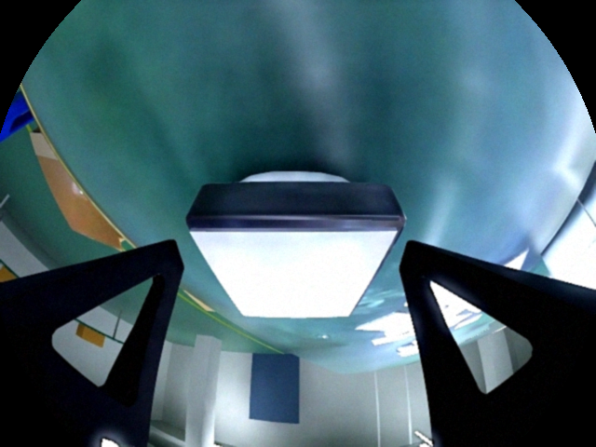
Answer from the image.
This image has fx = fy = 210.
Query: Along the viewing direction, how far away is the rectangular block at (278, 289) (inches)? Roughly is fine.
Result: 4
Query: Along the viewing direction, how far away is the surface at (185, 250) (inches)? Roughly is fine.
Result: 5
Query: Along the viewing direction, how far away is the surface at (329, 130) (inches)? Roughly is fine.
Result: 3
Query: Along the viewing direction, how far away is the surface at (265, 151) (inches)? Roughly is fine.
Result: 3
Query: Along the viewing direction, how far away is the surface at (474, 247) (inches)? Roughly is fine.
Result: 5
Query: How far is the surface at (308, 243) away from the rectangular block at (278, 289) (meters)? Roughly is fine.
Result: 0.04
